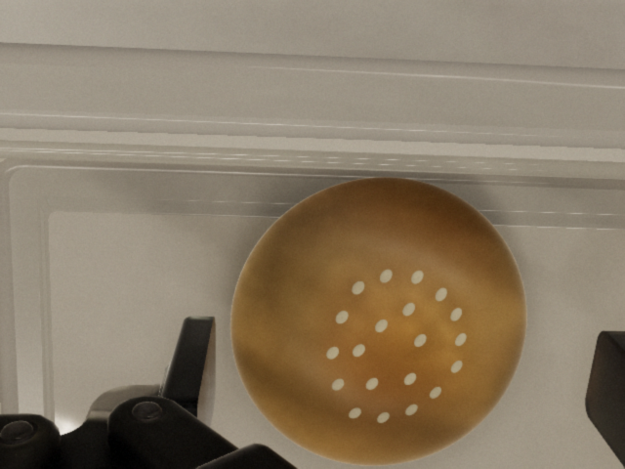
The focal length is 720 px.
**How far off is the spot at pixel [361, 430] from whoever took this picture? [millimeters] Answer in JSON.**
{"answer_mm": 166}

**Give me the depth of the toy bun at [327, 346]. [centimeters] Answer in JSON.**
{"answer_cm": 15.9}

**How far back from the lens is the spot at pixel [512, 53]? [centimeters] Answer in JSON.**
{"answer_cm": 17.3}

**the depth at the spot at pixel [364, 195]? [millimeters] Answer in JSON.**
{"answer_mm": 162}

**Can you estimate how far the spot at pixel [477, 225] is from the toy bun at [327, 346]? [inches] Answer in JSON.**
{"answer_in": 1.7}

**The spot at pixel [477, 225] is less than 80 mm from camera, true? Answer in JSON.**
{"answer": false}

